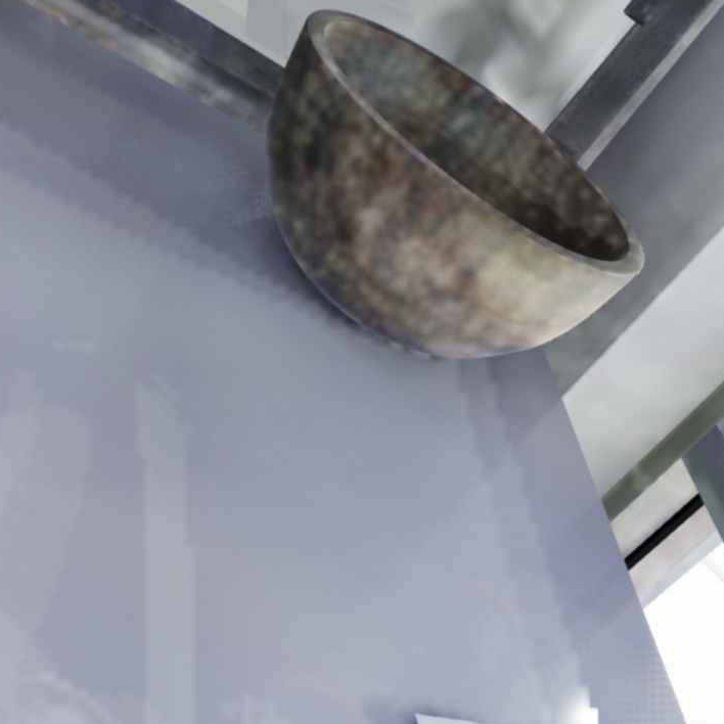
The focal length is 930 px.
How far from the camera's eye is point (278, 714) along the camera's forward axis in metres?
0.40

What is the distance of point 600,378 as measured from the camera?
826 millimetres

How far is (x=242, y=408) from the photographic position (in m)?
0.55

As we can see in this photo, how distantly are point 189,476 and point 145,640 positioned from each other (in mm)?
106

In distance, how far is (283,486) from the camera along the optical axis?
0.52m

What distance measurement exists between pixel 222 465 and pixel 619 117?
0.62 m

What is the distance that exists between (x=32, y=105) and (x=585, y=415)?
53.1 cm

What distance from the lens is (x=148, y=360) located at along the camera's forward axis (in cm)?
53.0

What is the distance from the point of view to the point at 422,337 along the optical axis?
0.67 metres

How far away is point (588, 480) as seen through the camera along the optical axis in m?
0.74

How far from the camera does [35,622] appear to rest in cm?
36.9

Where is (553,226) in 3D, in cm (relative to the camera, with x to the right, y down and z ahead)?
(16.8, -11.9, 81.4)

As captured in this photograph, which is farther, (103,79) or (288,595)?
(103,79)

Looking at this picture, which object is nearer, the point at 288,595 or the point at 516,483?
the point at 288,595

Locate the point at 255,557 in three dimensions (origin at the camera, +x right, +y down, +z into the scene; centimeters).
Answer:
(-5.3, 9.7, 46.4)

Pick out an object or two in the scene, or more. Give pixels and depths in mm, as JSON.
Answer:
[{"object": "large bowl", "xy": [380, 128], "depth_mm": 576}]

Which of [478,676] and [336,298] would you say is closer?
[478,676]

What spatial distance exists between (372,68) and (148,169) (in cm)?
21.9
